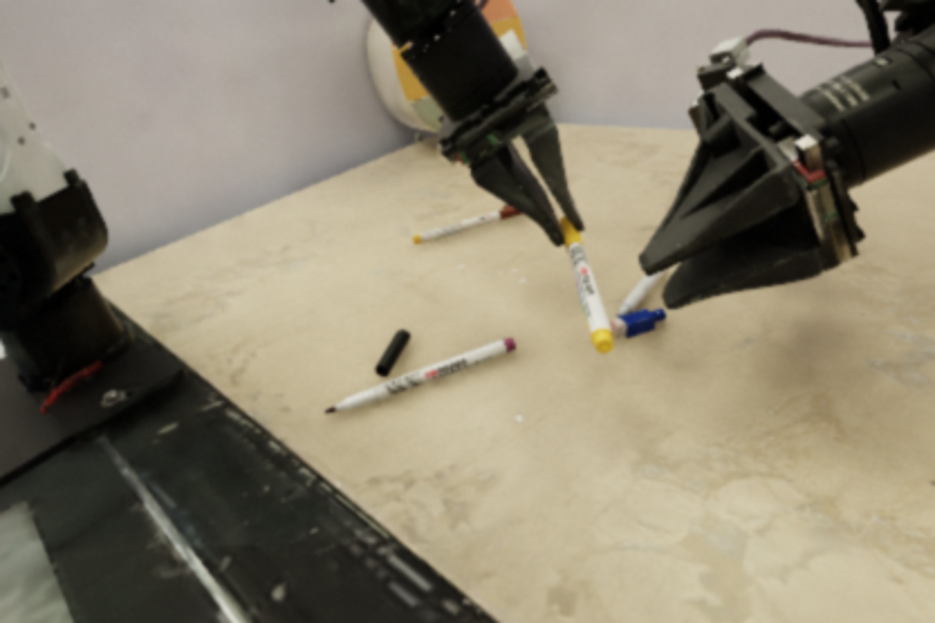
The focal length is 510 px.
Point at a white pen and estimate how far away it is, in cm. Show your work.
Pixel: (371, 393)
Opposite edges: (325, 411), (514, 343)
Span in pixels = sqrt((514 - 325)^2 + (411 - 343)^2) = 201 px
Real span: about 13.5 cm
Distance from the camera = focal length * real span / span in pixels = 510 * 13.5 / 201 = 34.3 cm
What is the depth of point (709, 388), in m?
0.314
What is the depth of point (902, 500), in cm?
23.7
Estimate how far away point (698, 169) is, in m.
0.283
